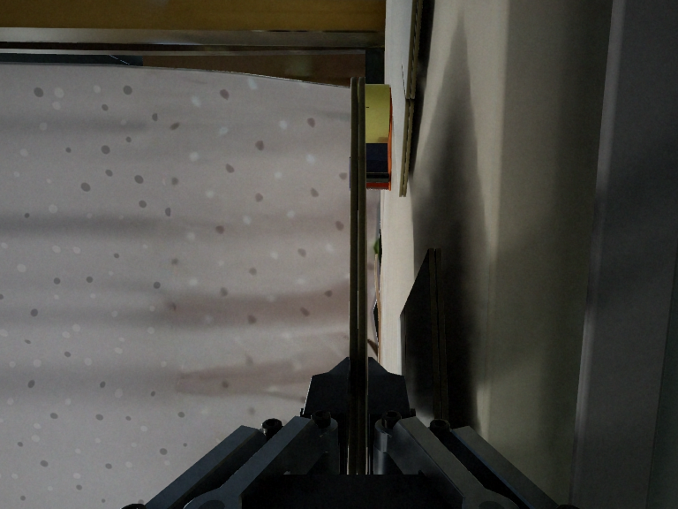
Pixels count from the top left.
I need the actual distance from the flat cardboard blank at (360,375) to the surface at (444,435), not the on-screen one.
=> 6.8 centimeters
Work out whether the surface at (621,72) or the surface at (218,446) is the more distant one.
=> The surface at (621,72)
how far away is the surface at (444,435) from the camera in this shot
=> 12.3 centimeters
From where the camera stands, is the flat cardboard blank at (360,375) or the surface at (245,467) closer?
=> The surface at (245,467)
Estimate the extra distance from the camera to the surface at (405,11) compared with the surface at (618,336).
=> 14.8 centimeters
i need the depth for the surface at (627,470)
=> 20.8 centimeters
